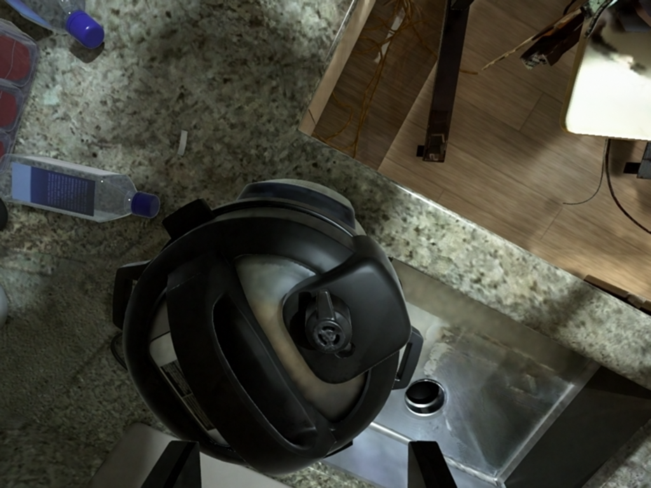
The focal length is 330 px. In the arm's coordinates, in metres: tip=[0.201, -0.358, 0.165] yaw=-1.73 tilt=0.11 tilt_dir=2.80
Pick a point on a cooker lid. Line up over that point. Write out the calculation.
Cooker lid: pixel (247, 360)
Where the gripper would land: (320, 302)
Gap right in the image ~ -0.052 m
Gap up in the image ~ -0.053 m
Image right, in the arm's axes = (cos(yaw), sin(yaw)) = (cos(-1.73), sin(-1.73)) = (-0.159, -0.987)
Image up, in the arm's axes = (-sin(yaw), cos(yaw)) = (0.987, -0.159)
Move = gap right * image right + gap up * image up = -0.052 * (-0.159, -0.987) + (-0.053) * (0.987, -0.159) = (-0.044, 0.060) m
Goal = tip + move = (0.201, -0.358) + (-0.044, 0.060) = (0.157, -0.298) m
Length of the move = sqrt((-0.044)**2 + 0.060**2) = 0.074 m
Lined up before the move (within 0.02 m)? 0.074 >= 0.02, so no
